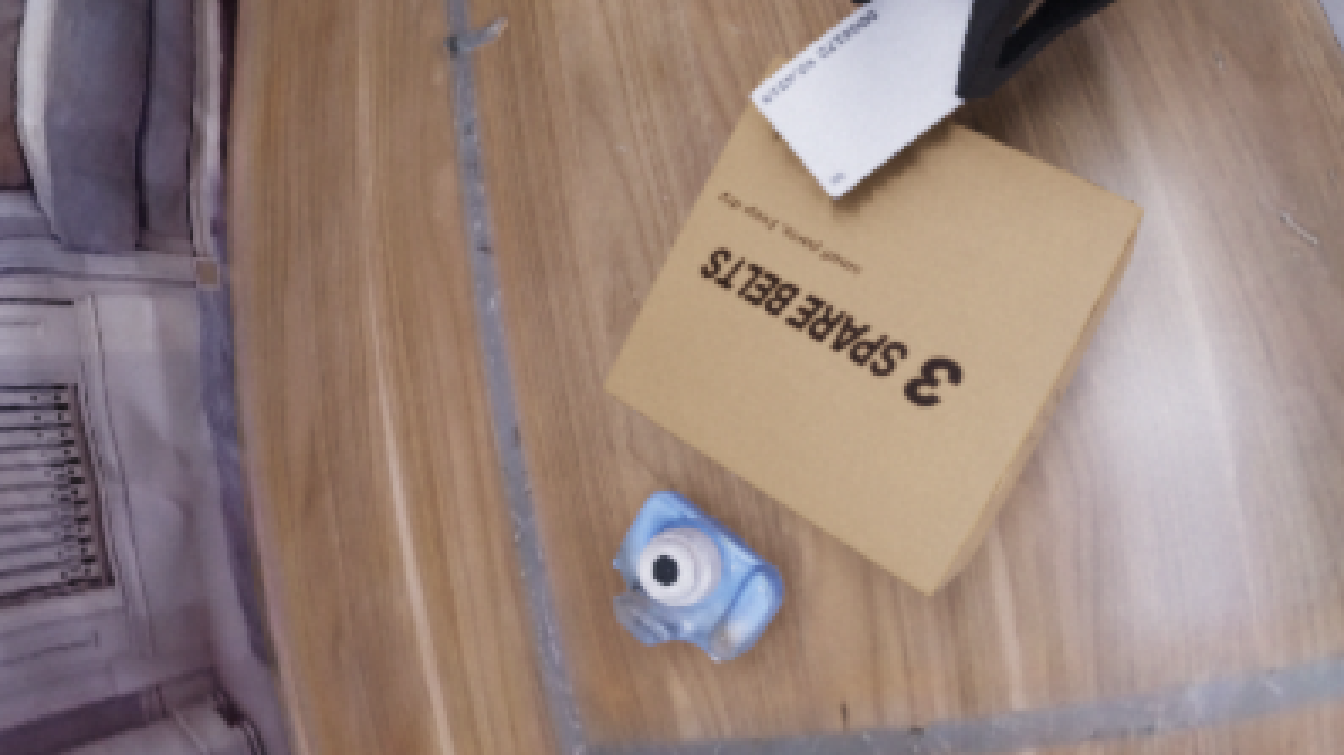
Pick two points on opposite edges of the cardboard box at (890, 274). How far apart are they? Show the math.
True span ~ 14.9 cm
Edges: (777, 501), (964, 127)
Span in the image = sqrt((964 - 777)**2 + (501 - 127)**2) = 418 px
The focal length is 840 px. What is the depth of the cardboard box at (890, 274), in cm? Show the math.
Distance from the camera = focal length * true span / span in the image = 840 * 14.9 / 418 = 29.9 cm
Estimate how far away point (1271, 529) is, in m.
0.300
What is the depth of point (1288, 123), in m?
0.291
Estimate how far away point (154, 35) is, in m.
0.516
